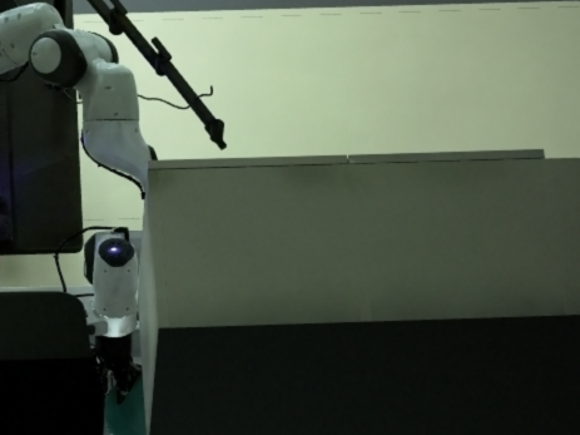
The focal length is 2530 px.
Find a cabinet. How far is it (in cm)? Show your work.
Position in the image: (336, 159)
Endpoints: (146, 165), (346, 158)
Span in pixels = sqrt((346 - 146)^2 + (165 - 158)^2) = 200 px
True span: about 34.1 cm
Distance from the camera = focal length * true span / span in pixels = 2530 * 34.1 / 200 = 431.4 cm
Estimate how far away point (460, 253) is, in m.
4.218
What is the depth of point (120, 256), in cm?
476.3
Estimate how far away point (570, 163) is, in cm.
431.1
